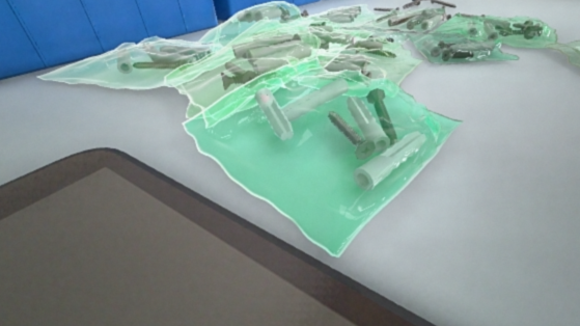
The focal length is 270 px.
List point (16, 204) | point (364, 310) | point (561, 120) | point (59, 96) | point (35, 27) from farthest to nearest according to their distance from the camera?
point (35, 27) > point (59, 96) > point (561, 120) > point (16, 204) > point (364, 310)

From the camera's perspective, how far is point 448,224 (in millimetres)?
54

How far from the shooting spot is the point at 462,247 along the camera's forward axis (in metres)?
0.049

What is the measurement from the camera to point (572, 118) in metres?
0.080

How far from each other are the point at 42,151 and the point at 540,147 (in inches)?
5.76

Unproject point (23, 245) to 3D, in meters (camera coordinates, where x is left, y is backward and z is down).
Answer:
(0.042, -0.051, 0.013)

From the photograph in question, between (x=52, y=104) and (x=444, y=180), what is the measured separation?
143 mm

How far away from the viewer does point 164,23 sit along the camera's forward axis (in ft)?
0.618

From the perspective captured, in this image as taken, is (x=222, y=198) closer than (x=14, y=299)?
No

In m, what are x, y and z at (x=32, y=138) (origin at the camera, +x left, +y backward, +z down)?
(0.079, -0.097, -0.008)

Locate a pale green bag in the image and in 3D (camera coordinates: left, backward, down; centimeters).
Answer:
(426, 16), at (-9.9, -17.9, -10.4)

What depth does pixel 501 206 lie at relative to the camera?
0.056 m

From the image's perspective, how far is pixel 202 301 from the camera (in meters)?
0.039

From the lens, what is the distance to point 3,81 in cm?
14.3

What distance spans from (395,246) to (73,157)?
0.075 m

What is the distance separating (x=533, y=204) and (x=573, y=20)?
0.257m

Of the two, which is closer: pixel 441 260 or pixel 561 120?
pixel 441 260

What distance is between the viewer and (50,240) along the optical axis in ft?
0.167
